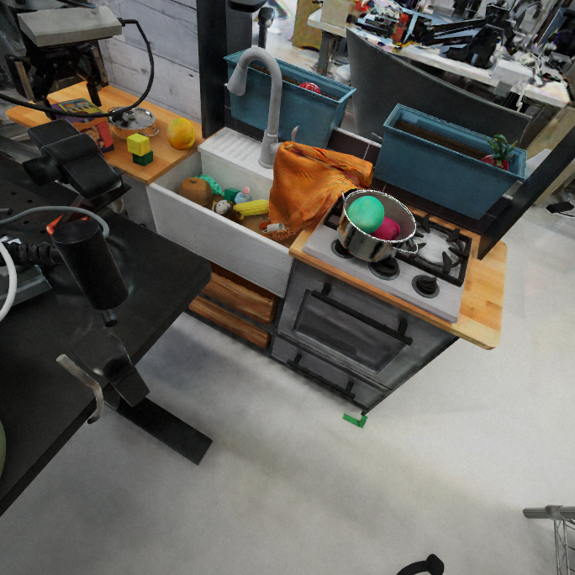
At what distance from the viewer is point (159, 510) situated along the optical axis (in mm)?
811

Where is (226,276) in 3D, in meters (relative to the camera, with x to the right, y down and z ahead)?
(-0.184, -0.032, 0.977)

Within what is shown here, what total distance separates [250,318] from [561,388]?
1.16m

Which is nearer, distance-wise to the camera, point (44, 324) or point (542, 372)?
point (44, 324)

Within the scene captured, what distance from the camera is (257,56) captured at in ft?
1.90

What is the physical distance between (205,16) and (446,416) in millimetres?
1226

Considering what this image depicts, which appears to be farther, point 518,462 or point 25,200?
point 518,462

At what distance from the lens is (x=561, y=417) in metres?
1.10

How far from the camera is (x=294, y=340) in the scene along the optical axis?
34.06 inches

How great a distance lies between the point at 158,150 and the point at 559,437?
1461 millimetres

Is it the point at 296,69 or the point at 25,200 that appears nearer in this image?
the point at 25,200

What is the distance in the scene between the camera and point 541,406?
1110 mm

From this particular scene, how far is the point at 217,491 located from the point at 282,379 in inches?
13.47

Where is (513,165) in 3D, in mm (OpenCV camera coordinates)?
(432, -234, 602)

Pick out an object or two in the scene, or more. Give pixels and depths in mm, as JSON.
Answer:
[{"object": "steel pot", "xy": [383, 249], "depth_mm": 522}, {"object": "orange towel", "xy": [295, 185], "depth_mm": 595}, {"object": "drawer", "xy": [337, 382], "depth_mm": 924}, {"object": "teal planter", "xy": [447, 170], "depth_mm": 596}, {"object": "faucet", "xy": [238, 74], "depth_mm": 620}]

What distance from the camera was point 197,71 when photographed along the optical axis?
0.70 meters

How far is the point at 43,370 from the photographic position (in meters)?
0.29

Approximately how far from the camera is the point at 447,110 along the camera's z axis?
0.62 metres
